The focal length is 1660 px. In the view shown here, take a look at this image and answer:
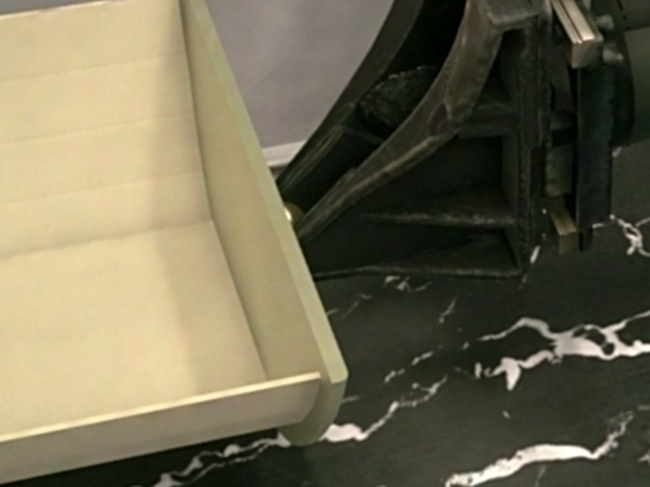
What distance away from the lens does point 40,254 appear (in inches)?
21.96

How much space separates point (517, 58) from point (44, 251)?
0.614 feet

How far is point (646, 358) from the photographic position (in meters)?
0.561

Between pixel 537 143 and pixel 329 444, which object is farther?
pixel 329 444

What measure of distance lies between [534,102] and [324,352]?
3.81 inches

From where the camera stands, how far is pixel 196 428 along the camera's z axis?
43.7 centimetres

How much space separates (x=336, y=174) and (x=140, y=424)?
12.7 cm

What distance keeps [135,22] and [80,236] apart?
0.077m

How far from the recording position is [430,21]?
0.497 metres

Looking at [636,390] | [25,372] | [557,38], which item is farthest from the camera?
[636,390]

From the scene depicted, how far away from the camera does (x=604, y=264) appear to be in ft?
1.947

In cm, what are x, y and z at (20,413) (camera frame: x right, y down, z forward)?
(-9.0, 5.0, 49.9)

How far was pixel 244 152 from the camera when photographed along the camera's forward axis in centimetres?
49.9

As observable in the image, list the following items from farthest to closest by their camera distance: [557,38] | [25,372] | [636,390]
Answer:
[636,390]
[25,372]
[557,38]

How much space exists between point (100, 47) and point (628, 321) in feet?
0.672

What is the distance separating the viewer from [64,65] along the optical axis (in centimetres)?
57.6

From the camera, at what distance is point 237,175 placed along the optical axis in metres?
0.514

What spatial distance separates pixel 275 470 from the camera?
52.2 centimetres

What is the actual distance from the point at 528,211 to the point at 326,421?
0.363ft

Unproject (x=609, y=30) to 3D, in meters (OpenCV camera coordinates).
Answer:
(0.077, -0.058, 0.450)

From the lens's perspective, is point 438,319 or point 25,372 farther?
point 438,319

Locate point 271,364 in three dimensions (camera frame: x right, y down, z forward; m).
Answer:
(-0.016, 0.036, 0.497)

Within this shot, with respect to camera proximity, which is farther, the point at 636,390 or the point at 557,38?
the point at 636,390
